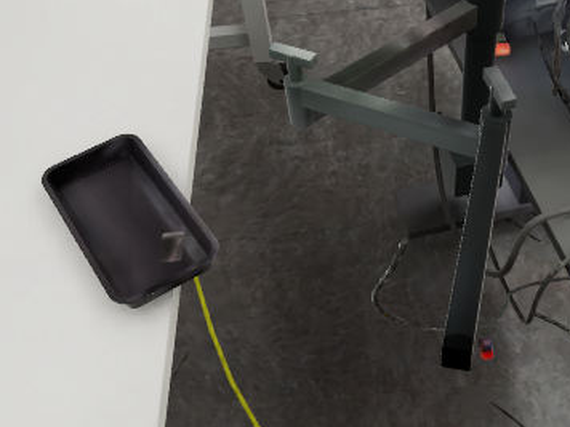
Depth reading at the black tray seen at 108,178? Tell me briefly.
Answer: From the viewpoint of this photo, the black tray seen at 108,178 is 3.1ft away.
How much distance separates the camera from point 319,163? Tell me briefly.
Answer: Point 319,163 appears at a camera distance of 6.6ft.
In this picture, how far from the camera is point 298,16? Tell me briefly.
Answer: The distance from the camera to point 298,16 is 8.1ft.
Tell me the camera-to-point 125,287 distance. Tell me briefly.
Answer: The depth of point 125,287 is 2.7ft.
